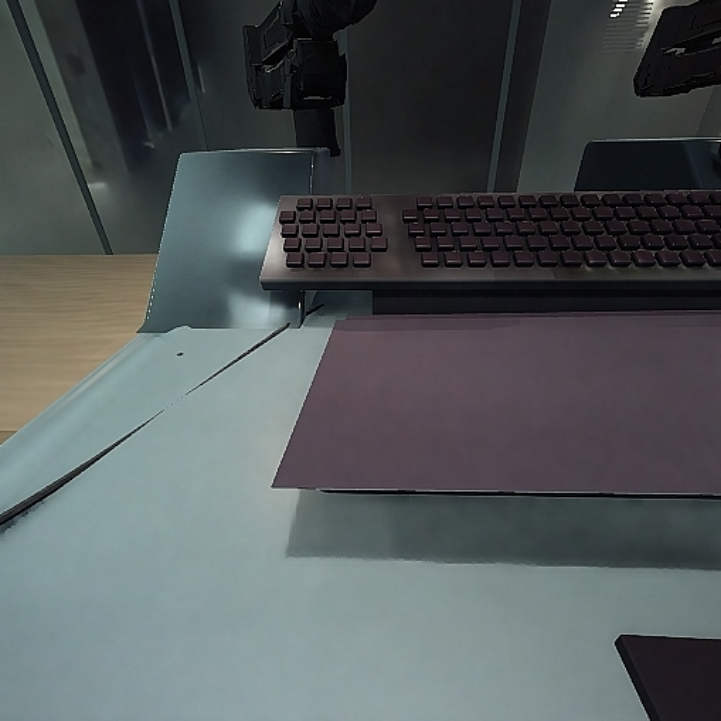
- So how far away from us is the dark rectangular panel at pixel (419, 414) in this picture?
- 6 inches
- Find the depth of the point at (455, 495).
- 7 inches
- Determine whether the point at (315, 310) is positioned farther from the camera than the point at (296, 258). Answer yes or no.
- yes
- ok so the point at (592, 496) and the point at (690, 643), which one is further away from the camera in this shot
- the point at (592, 496)
